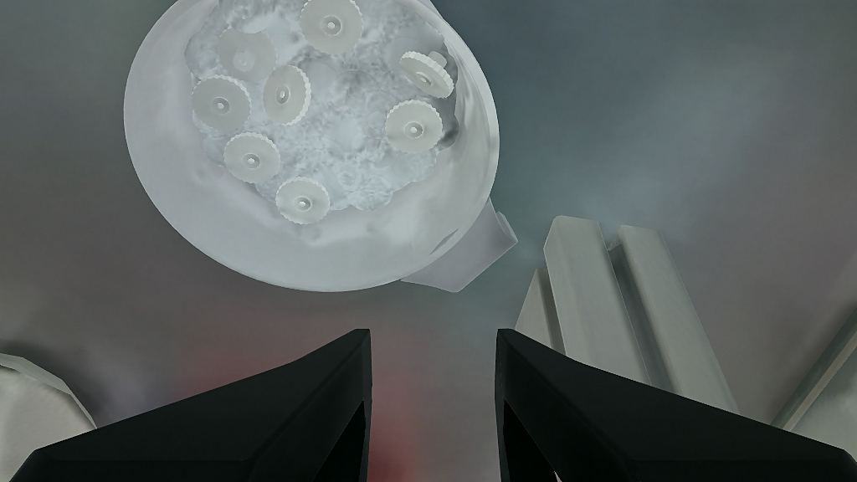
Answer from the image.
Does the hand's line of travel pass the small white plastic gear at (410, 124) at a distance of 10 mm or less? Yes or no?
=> no
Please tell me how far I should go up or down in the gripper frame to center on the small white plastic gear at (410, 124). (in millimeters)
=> It's 24 mm up.
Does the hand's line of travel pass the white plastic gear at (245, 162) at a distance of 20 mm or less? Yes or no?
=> no
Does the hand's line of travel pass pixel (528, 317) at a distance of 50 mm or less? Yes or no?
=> no
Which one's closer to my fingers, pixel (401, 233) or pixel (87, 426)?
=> Pixel (401, 233) — that one's closer.
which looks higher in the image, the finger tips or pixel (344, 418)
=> The finger tips are higher in the image.
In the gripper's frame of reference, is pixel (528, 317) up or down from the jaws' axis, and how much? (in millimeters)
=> Shift 61 mm down.
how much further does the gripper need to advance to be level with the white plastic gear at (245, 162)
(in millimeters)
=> About 86 mm.
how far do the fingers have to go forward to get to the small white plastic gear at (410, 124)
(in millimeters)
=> Roughly 83 mm ahead of the tips.
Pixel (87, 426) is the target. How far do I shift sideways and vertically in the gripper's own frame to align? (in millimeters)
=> It's 139 mm left and 112 mm down in the gripper's frame.
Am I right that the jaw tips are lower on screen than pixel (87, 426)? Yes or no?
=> No.
